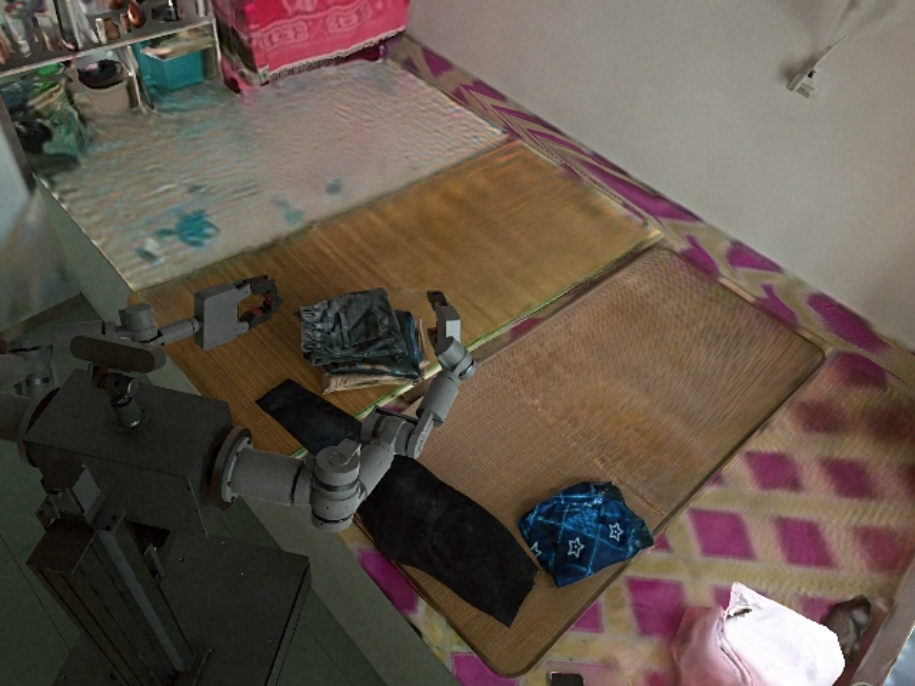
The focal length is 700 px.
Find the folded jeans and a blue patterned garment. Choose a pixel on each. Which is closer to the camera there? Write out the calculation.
Folded jeans: pixel (365, 332), depth ≈ 223.0 cm
Blue patterned garment: pixel (586, 522), depth ≈ 193.0 cm
Comparison: 193.0 < 223.0
Closer to the camera: blue patterned garment
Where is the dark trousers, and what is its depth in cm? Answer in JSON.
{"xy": [491, 580], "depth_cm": 182.0}
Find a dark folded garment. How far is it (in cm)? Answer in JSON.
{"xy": [411, 369], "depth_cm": 220.6}
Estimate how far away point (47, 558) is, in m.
1.175
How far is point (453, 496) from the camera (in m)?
1.974
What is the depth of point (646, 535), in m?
1.940
